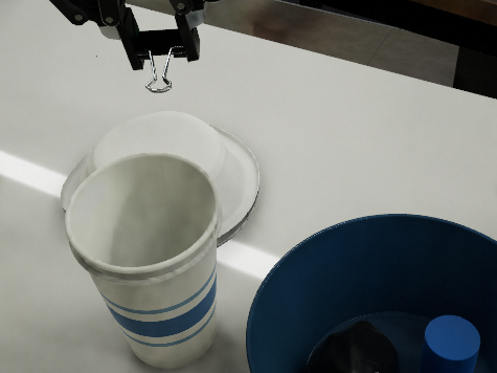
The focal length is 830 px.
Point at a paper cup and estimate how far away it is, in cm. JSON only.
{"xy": [120, 233], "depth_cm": 52.5}
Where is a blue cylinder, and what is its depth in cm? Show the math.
Pixel: (456, 334)
Edges: (420, 360), (473, 369)
Size in the image = sqrt((473 - 420)**2 + (369 - 360)**2) = 54 px
True size ~ 2.8 cm
Depth = focal length * true size / size in the image = 830 * 2.8 / 54 = 43.0 cm
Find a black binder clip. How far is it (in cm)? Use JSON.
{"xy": [152, 40], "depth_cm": 53.4}
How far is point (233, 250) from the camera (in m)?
0.596
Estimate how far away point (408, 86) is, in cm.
68.9
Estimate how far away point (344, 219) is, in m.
0.602
